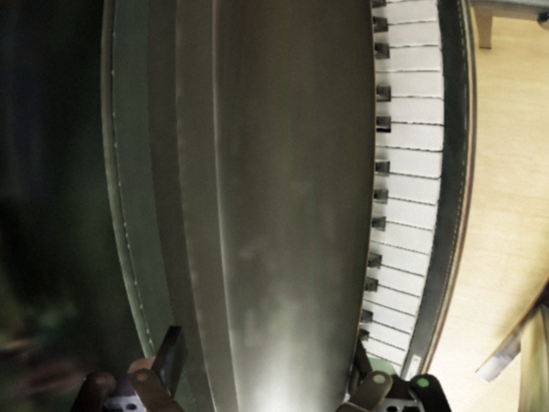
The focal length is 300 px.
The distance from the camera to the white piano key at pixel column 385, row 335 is 30.1 centimeters.
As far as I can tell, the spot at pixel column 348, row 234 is 10.1 centimeters from the camera.
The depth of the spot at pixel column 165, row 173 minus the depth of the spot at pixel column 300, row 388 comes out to 24.5 centimeters.
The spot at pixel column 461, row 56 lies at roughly 21.2 centimeters from the camera.
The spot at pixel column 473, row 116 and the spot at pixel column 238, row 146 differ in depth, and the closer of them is the spot at pixel column 238, row 146.
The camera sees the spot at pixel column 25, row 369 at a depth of 23.5 centimeters.
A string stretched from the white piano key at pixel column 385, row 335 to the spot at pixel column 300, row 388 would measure 21.7 centimeters.
